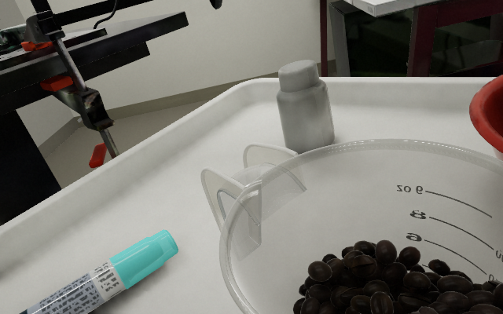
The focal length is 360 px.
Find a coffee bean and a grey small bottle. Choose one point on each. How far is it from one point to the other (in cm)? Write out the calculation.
Coffee bean: pixel (444, 286), depth ≈ 11.1 cm
Grey small bottle: pixel (313, 109), depth ≈ 28.3 cm
Offset across the image ≈ 7.8 cm
Depth offset = 28.3 - 11.1 = 17.2 cm
Straight-line distance = sqrt(offset across the image^2 + depth offset^2) = sqrt(7.8^2 + 17.2^2) = 18.9 cm
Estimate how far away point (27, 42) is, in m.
0.402
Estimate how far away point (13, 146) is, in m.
0.442
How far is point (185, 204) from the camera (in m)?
0.280
